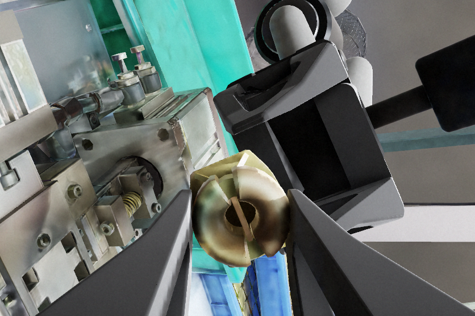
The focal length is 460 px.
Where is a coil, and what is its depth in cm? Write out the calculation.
Location: (236, 224)
Endpoints: (217, 161), (258, 257)
Apparent size = √((258 - 217)² + (257 - 161)²) = 104 px
Real size ≈ 3.0 cm
Distance = focal length · real size / apparent size = 460 · 3.0 / 104 = 13.3 cm
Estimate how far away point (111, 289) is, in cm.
7.1
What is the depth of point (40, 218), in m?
0.259
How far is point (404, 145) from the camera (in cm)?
86.1
